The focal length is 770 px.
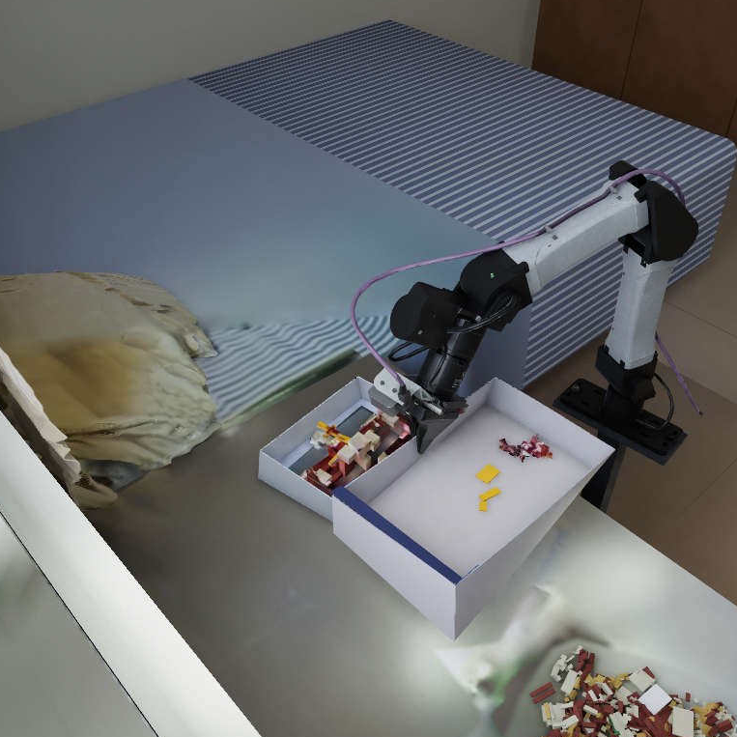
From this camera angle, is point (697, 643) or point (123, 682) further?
point (697, 643)

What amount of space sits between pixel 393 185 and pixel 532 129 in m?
0.53

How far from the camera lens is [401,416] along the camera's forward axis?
4.071 feet

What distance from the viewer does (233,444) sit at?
1.26 metres

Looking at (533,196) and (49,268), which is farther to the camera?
(533,196)

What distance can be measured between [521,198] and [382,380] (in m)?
1.13

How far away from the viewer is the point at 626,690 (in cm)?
92.7

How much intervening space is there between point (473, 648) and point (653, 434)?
49.5 cm

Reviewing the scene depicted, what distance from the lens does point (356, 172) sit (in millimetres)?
2048

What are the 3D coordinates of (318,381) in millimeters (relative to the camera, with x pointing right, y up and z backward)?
(-93, -24, -1425)

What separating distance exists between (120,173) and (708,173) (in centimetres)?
158.5

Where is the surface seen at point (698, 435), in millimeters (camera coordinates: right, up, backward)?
(840, -170, -1931)

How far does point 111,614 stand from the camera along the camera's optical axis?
0.69 m

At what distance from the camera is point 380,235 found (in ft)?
5.93

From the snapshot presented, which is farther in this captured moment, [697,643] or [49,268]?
[49,268]

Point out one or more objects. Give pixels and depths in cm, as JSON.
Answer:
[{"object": "shallow white box", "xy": [470, 553], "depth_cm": 98.2}]

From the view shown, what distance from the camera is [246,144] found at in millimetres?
2176

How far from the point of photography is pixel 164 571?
1.07 m
